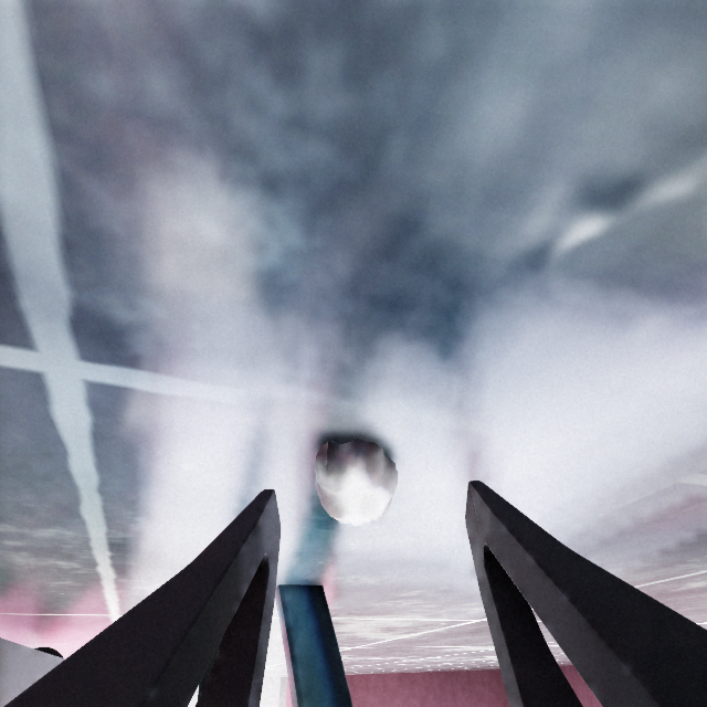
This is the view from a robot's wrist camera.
**Question:** Checking: how far is the plaster chunk near (359,474) from my camera right now (cm)? Format: JSON
**Answer:** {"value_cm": 12.2}

**Question:** Which one is closer to the lens, pixel (254,393) or pixel (443,470), in this image? Format: JSON
**Answer:** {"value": "pixel (254,393)"}

**Question:** What's the distance to pixel (196,407) from the camera position (cm)? Format: JSON
**Answer:** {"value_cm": 10.7}

**Question:** Answer this for the image: pixel (704,62) closer to the camera than pixel (3,401)? Format: JSON
**Answer:** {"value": true}

**Question:** Tell me if pixel (197,362) is farther away than pixel (246,432). Format: JSON
**Answer:** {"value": false}

**Question:** Estimate the distance that separates pixel (246,432) and the plaster chunk near (359,474). (in cm) Format: JSON
**Answer:** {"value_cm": 3.5}

